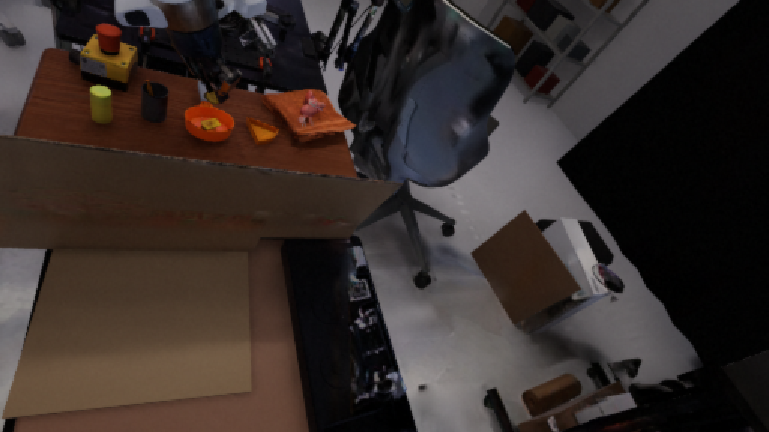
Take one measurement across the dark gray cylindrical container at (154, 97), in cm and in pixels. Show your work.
True size ~ 7.2 cm
Opposite edges: (154, 82), (154, 122)
Apparent size = 122 - 82 = 40 px
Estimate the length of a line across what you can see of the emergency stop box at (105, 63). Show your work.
True size ~ 9.6 cm
Opposite edges: (88, 80), (125, 45)
Apparent size = sqrt((125 - 88)**2 + (80 - 45)**2) = 51 px
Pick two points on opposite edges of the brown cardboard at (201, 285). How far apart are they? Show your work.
True size ~ 37.2 cm
Opposite edges: (201, 160), (201, 397)
Apparent size = 397 - 160 = 237 px
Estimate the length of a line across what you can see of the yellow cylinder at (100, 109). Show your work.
True size ~ 6.6 cm
Opposite edges: (99, 85), (102, 124)
Apparent size = sqrt((102 - 99)**2 + (124 - 85)**2) = 39 px
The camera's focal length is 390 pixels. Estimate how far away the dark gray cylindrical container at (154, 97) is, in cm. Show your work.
Depth = focal length * true size / apparent size = 390 * 7.2 / 40 = 70.2 cm
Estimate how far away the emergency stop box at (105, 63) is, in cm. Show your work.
Depth = focal length * true size / apparent size = 390 * 9.6 / 51 = 73.4 cm
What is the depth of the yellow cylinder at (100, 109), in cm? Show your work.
Depth = focal length * true size / apparent size = 390 * 6.6 / 39 = 66.0 cm
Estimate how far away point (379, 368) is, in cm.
72.5
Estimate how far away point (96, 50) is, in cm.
71.9
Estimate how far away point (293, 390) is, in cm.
68.6
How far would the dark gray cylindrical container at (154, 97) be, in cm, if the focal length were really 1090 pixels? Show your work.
Depth = focal length * true size / apparent size = 1090 * 7.2 / 40 = 196.2 cm
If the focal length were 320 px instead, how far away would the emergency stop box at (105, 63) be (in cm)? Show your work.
Depth = focal length * true size / apparent size = 320 * 9.6 / 51 = 60.2 cm
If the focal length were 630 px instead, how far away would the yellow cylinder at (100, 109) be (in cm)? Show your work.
Depth = focal length * true size / apparent size = 630 * 6.6 / 39 = 106.6 cm
